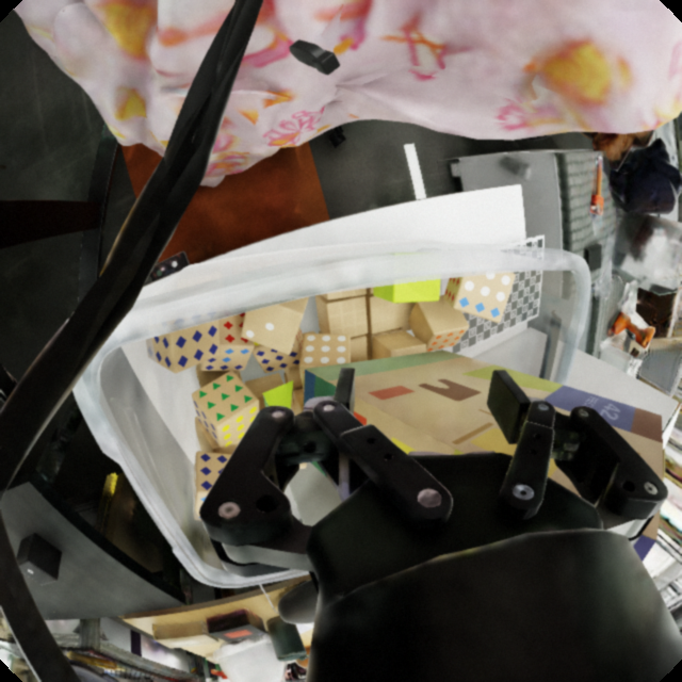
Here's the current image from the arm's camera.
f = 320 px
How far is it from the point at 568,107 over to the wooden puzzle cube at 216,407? 37.7 cm
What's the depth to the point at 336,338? 37.0 cm
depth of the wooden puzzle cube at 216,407 31.2 cm
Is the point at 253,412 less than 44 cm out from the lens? Yes
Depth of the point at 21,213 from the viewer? 33.0 cm
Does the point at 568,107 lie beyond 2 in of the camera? Yes
